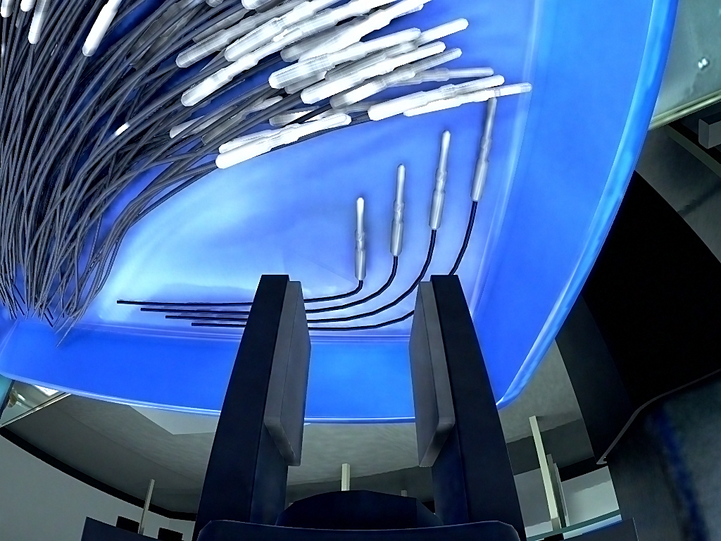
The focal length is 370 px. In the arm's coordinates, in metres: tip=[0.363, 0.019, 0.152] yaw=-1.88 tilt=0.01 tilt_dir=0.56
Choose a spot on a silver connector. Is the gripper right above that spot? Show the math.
Silver connector: at (489, 123)
Going straight down, the gripper lands at: (360, 199)
Gap right in the image ≈ 0.044 m
Gap up in the image ≈ 0.033 m
Image right, in the arm's axes = (cos(yaw), sin(yaw)) = (cos(-1.88), sin(-1.88)) = (-0.304, -0.953)
Image up, in the arm's axes = (-sin(yaw), cos(yaw)) = (0.953, -0.304)
Move = gap right × image right + gap up × image up = 0.044 × (-0.304, -0.953) + 0.033 × (0.953, -0.304) = (0.018, -0.052) m
Goal = tip + move = (0.363, 0.019) + (0.018, -0.052) = (0.381, -0.033) m
Distance to move = √(0.018² + (-0.052)²) = 0.055 m
Lined up (within 0.02 m)? 0.055 ≥ 0.02, so no
